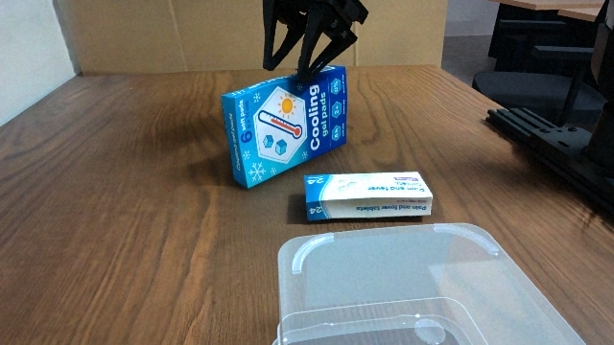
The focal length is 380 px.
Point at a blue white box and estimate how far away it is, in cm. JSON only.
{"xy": [266, 127], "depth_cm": 41.5}
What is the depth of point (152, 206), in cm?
39.5
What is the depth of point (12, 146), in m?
0.521
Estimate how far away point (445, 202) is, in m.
0.398
